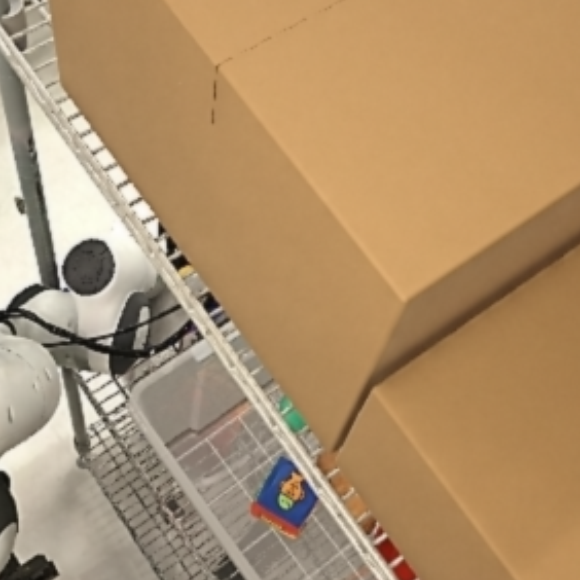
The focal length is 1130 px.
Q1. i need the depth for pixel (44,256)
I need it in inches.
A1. 58 inches

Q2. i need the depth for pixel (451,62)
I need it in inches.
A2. 26 inches

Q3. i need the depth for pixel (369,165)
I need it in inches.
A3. 25 inches

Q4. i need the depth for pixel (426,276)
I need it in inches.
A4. 24 inches

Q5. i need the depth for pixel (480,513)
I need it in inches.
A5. 27 inches

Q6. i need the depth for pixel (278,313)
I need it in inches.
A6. 31 inches

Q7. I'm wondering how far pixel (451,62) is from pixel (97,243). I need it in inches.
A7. 32 inches

